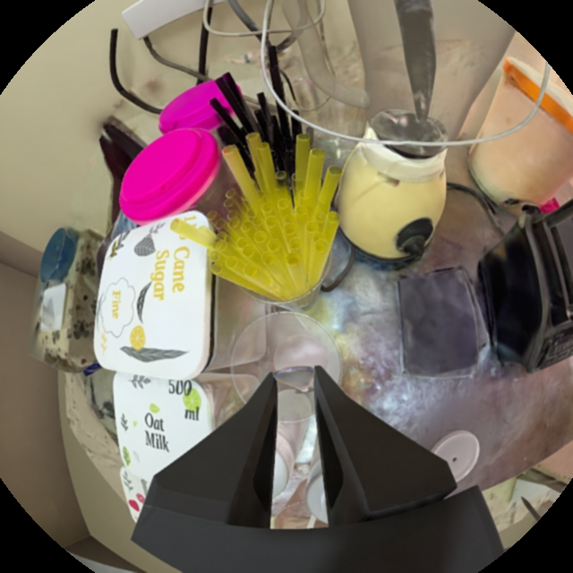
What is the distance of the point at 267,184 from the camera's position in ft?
0.525

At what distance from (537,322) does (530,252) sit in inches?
3.47

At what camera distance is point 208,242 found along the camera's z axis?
155mm

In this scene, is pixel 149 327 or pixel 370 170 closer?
pixel 149 327

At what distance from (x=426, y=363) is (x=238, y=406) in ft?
0.852

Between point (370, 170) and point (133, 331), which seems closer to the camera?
point (133, 331)

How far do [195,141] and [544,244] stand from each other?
1.367 ft

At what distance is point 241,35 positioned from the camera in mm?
187

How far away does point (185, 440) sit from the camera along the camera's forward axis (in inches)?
6.15

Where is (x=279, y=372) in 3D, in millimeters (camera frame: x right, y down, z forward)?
(-3, 34, 90)

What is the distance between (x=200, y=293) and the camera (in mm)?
161

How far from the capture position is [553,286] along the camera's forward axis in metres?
0.153

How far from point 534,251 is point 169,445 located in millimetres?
449

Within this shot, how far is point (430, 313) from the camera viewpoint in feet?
0.992

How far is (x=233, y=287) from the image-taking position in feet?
0.743

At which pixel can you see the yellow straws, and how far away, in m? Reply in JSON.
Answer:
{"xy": [271, 260], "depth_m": 0.150}

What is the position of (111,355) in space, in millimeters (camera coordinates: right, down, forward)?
(-156, 62, 165)

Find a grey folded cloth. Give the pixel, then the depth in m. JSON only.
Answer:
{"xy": [442, 311], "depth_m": 0.299}

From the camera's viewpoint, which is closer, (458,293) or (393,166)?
(393,166)
